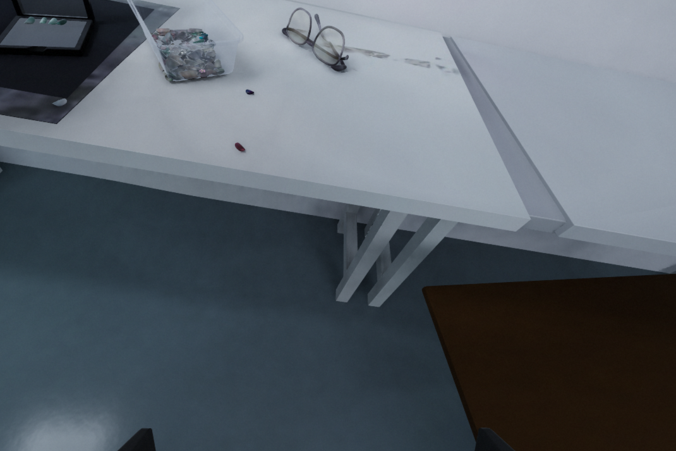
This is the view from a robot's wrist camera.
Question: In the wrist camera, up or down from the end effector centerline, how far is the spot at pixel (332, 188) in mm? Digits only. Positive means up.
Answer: 14

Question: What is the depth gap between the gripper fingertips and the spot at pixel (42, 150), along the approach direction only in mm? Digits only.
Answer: 242

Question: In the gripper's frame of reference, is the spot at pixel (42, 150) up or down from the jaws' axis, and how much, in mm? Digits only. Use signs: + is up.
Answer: 53

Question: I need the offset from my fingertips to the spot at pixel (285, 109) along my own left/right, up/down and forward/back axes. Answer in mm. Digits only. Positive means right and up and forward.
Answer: -33, 93, 334

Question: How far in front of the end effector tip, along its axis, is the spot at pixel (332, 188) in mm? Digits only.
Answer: 239

